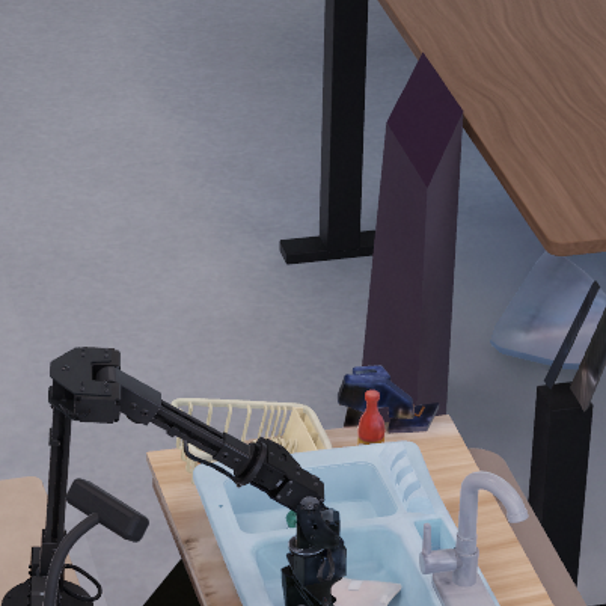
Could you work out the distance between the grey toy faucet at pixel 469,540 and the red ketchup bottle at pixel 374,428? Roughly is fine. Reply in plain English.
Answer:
Roughly 0.4 m.
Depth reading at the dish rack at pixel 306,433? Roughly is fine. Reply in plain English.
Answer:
Roughly 3.2 m from the viewpoint.
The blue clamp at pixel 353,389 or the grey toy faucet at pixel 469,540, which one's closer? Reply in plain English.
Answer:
It looks like the grey toy faucet is nearer.
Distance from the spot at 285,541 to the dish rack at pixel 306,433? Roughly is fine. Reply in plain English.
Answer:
Roughly 0.3 m.
